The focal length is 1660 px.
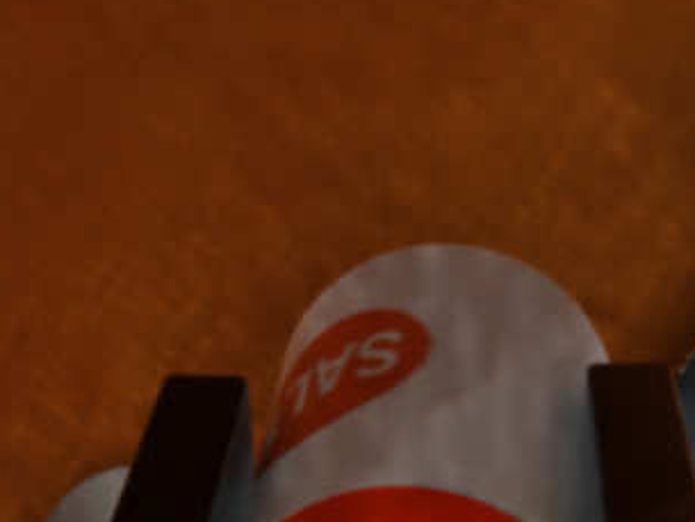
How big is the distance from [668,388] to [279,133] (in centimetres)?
9.6

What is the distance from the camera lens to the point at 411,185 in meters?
0.222

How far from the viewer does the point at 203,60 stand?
0.220m

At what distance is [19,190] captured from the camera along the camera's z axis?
0.232 metres

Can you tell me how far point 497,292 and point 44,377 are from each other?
0.106 metres

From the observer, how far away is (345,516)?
0.118 metres

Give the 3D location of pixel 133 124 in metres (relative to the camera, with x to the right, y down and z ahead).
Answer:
(-0.028, -0.018, 0.225)

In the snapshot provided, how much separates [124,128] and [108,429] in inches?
1.77

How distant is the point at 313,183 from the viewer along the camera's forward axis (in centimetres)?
22.4

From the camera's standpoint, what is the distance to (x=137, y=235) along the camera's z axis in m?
0.231

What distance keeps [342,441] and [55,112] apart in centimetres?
11.1

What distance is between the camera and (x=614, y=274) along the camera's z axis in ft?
0.729

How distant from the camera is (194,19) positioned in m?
0.219

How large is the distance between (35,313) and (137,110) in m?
0.034

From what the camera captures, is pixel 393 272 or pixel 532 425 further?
pixel 393 272

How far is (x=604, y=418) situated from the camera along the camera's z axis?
133 mm

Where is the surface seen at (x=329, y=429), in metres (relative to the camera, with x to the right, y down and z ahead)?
(-0.001, 0.013, 0.132)

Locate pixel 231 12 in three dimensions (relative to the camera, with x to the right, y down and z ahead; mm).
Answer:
(-15, -32, 218)

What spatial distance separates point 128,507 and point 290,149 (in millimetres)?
103
